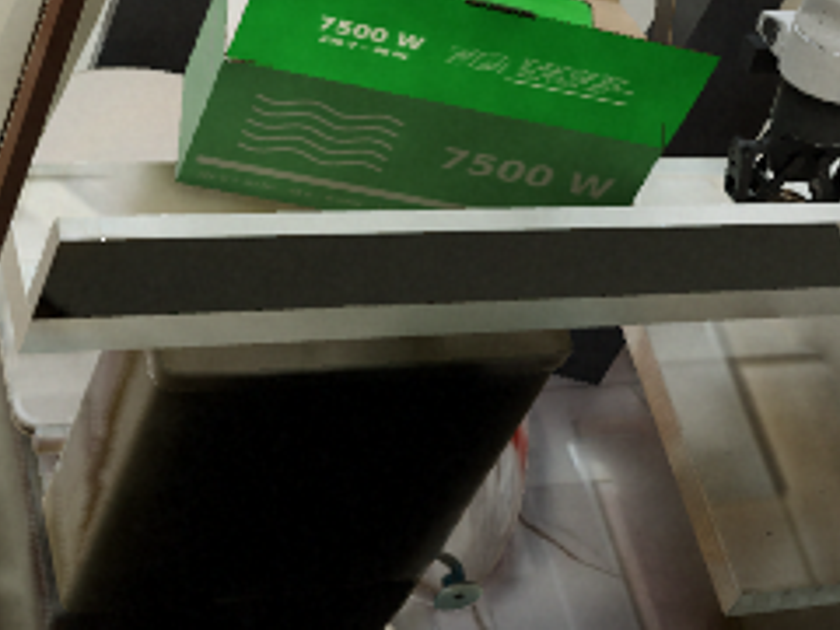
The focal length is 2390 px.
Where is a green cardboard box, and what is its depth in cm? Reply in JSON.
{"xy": [523, 110], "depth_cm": 194.5}
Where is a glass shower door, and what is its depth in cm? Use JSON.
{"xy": [43, 85], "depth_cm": 161.0}
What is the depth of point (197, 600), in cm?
227.9
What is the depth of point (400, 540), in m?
2.324
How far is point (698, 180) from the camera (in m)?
2.221
